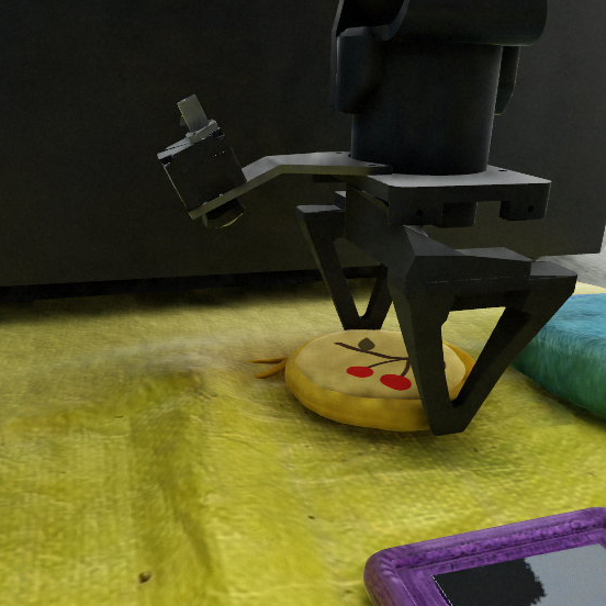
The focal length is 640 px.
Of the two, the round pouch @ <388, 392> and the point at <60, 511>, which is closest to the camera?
The point at <60, 511>.
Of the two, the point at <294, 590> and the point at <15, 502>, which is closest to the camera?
The point at <294, 590>.
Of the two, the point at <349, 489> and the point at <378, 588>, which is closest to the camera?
The point at <378, 588>.
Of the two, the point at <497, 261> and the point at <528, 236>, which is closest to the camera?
The point at <497, 261>.
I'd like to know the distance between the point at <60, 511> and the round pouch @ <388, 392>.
138 mm.
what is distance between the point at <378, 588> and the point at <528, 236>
346 mm.
